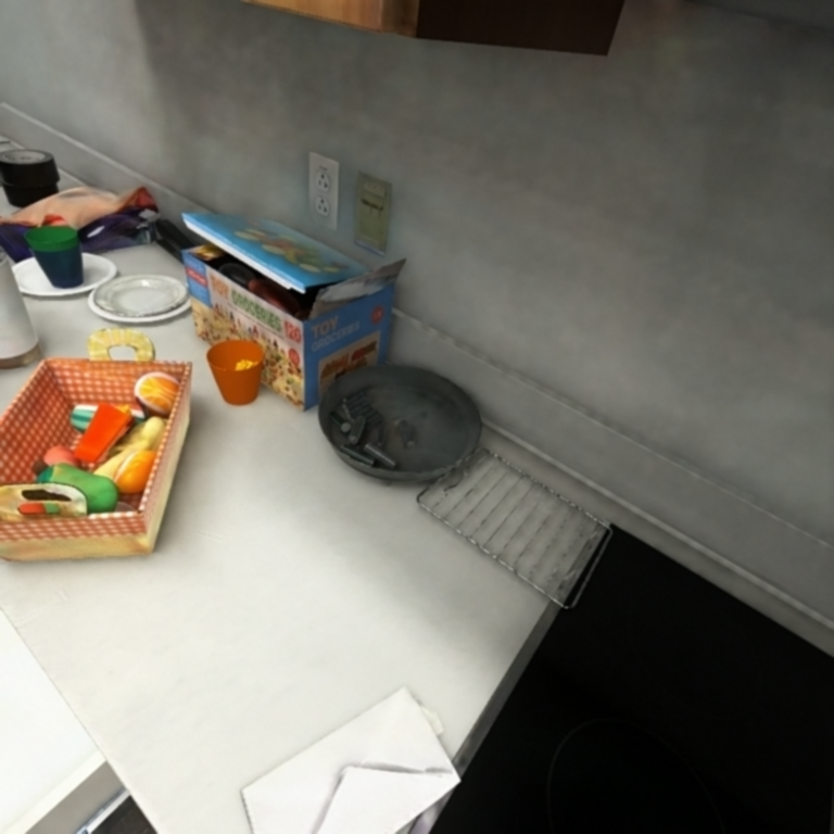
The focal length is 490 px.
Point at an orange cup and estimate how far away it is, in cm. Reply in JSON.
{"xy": [232, 389], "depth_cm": 72.5}
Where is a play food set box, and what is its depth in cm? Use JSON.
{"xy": [345, 300], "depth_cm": 70.5}
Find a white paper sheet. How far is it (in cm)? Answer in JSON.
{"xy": [370, 778], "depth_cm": 41.9}
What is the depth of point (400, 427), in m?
0.752
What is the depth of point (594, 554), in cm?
63.1
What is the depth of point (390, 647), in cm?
51.4
